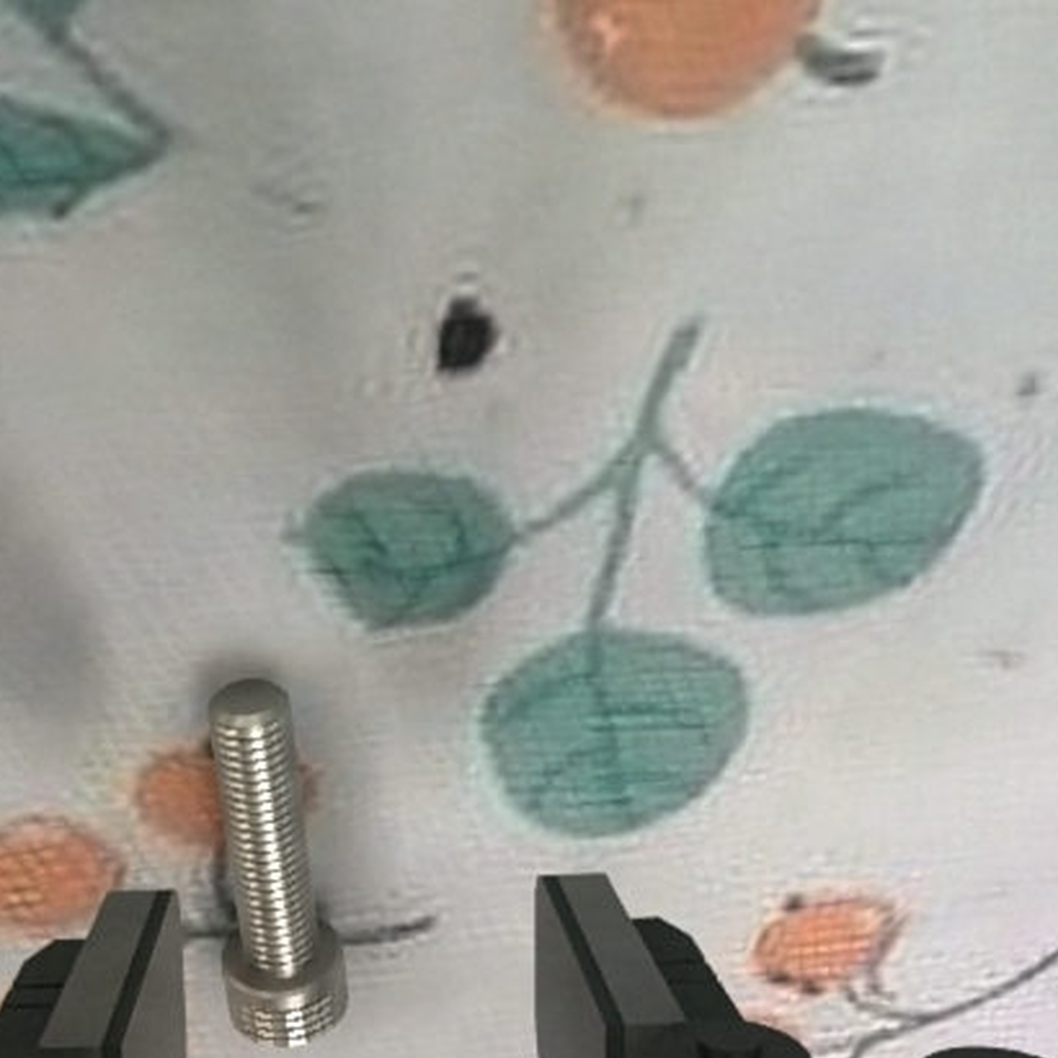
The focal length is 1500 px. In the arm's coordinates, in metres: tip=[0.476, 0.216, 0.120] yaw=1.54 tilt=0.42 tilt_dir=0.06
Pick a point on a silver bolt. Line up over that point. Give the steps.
Silver bolt: pixel (282, 958)
Where the gripper would land: (338, 733)
Offset right in the image ≈ -0.008 m
Offset up in the image ≈ -0.026 m
Image right, in the arm's axes = (cos(yaw), sin(yaw)) = (cos(1.54), sin(1.54)) = (0.031, 1.000)
Image up, in the arm's axes = (-sin(yaw), cos(yaw)) = (-1.000, 0.031)
Move = offset right × image right + offset up × image up = -0.008 × (0.031, 1.000) + (-0.026) × (-1.000, 0.031) = (0.026, -0.009) m
New position = tip + move = (0.476, 0.216) + (0.026, -0.009) = (0.502, 0.207) m
Distance to move = √(0.026² + (-0.009)²) = 0.028 m
Lined up before the move (within 0.02 m)? 0.028 ≥ 0.02, so no
